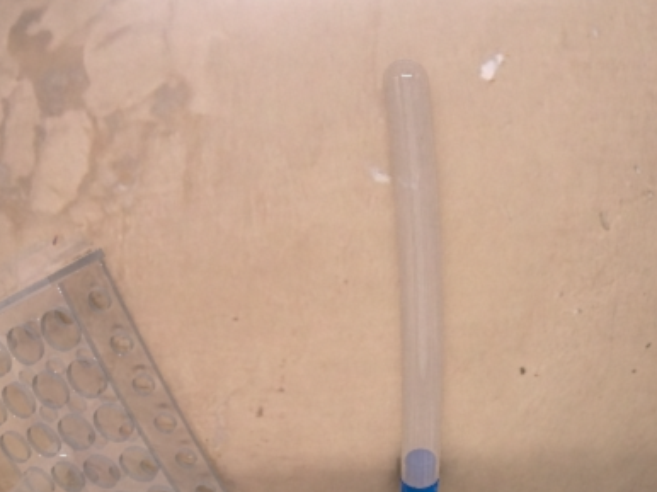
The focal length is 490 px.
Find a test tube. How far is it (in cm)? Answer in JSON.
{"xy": [421, 247], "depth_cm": 14.1}
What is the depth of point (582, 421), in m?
0.168
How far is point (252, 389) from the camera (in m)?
0.187
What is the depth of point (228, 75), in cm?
14.5
